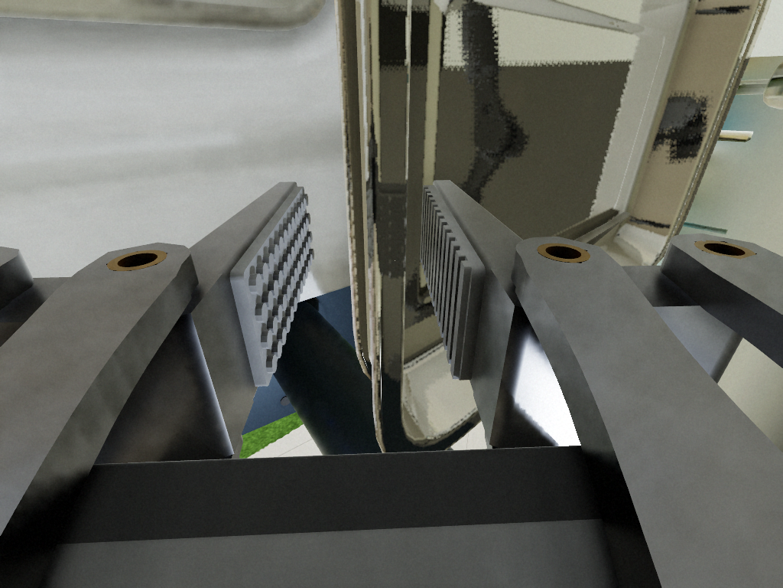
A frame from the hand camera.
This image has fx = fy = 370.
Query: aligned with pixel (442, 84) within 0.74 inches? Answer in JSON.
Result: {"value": false}
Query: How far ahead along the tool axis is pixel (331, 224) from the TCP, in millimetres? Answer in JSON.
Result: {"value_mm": 70}
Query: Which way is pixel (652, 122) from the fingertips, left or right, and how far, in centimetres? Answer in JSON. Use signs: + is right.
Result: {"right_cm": 19.7}
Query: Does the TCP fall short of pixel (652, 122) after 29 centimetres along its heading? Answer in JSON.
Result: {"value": false}
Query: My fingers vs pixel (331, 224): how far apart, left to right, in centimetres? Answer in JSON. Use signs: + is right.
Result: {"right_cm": -1.8}
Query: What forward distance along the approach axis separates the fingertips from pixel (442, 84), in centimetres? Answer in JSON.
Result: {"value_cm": 3.5}
